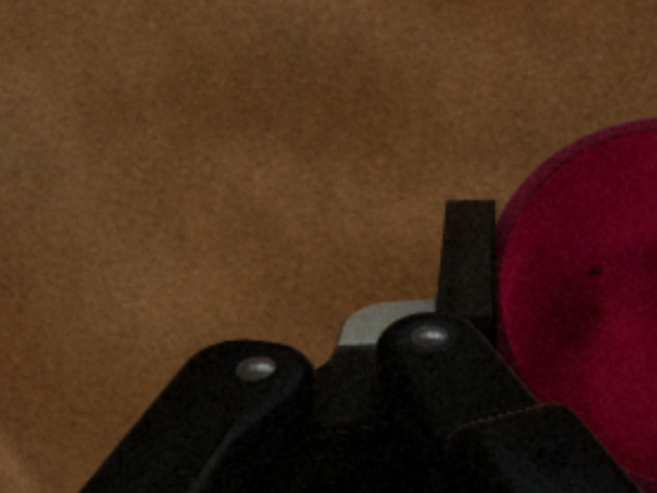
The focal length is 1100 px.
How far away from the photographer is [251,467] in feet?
0.356

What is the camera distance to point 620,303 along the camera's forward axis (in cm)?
17.8

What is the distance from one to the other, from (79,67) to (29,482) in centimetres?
10.1

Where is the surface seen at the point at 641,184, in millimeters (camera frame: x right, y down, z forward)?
(49, -10, 168)

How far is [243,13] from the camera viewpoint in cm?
28.5

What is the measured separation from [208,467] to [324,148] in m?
0.175

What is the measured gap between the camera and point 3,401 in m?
0.261

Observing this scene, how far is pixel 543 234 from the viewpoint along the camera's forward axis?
6.55 inches

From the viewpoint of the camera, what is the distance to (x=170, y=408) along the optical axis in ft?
0.365

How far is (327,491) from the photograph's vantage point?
0.119m

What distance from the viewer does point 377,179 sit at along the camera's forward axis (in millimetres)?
269

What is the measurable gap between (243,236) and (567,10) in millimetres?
101

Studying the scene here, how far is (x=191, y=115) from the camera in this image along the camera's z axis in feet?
0.911

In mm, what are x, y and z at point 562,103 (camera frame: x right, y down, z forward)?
(59, -36, 271)

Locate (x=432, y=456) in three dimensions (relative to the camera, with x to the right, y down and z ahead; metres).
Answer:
(0.010, 0.020, 0.105)
